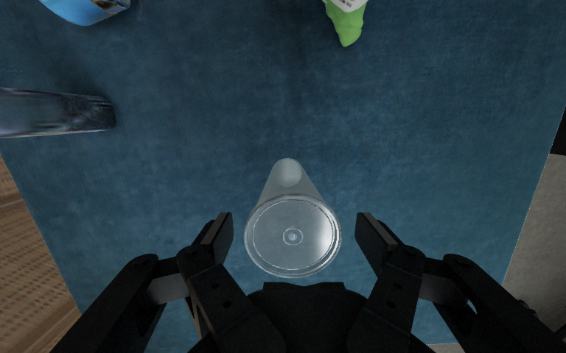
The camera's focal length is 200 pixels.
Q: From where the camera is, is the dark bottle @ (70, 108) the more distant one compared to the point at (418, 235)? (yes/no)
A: No.
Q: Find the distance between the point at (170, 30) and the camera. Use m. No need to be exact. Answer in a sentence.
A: The estimated depth of the point at (170, 30) from the camera is 0.21m.
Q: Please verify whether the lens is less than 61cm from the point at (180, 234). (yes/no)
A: Yes.
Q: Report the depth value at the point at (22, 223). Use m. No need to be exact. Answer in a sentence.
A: The point at (22, 223) lies at roughly 0.70m from the camera.
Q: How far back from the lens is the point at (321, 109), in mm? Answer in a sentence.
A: The point at (321, 109) appears at a camera distance of 233mm.
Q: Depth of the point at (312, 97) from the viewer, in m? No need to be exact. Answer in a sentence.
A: In this image, the depth of the point at (312, 97) is roughly 0.23m.
